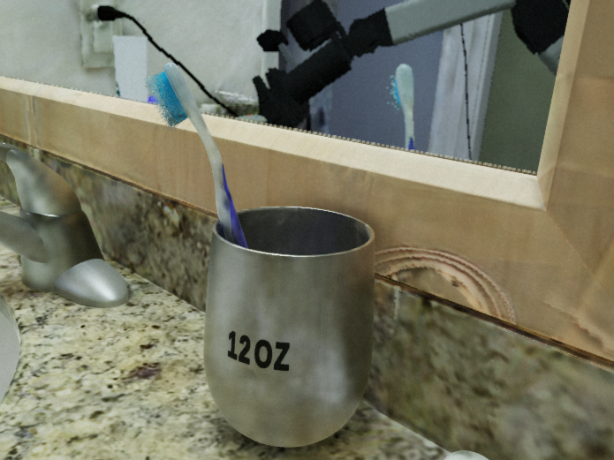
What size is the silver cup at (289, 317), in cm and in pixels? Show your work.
Real span ≈ 12.5 cm
Edges: (283, 446), (295, 206)
Apparent span = √((295 − 283)² + (446 − 206)²) = 240 px
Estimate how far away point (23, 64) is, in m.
0.620
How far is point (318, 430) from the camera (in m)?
0.275
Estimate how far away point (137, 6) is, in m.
0.441
